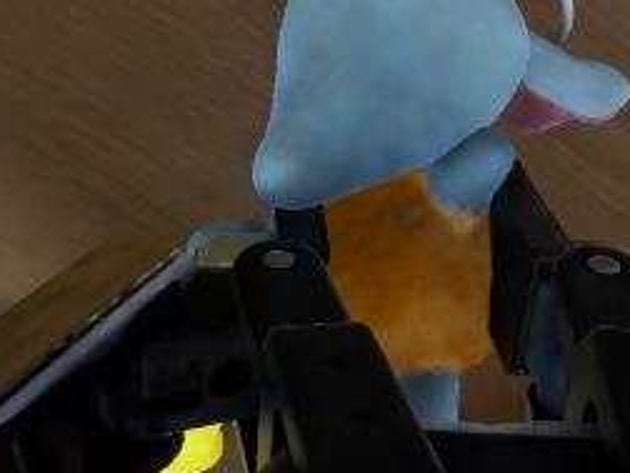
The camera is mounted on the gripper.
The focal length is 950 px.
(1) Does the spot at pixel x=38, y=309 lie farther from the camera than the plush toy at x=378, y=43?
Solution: no
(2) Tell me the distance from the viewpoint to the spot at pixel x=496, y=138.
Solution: Seen from the camera, the spot at pixel x=496, y=138 lies at a depth of 14.9 centimetres.
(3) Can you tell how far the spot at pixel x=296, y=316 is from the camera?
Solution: The range from the camera to the spot at pixel x=296, y=316 is 11.2 centimetres.
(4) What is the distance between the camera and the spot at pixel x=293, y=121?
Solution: From where the picture was taken, the spot at pixel x=293, y=121 is about 13.3 centimetres away.
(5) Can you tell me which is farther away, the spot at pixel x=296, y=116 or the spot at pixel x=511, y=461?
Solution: Checking the spot at pixel x=296, y=116 against the spot at pixel x=511, y=461, the farther from the camera turns out to be the spot at pixel x=296, y=116.
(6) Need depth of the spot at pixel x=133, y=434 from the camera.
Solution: The spot at pixel x=133, y=434 sits 12.2 centimetres from the camera.
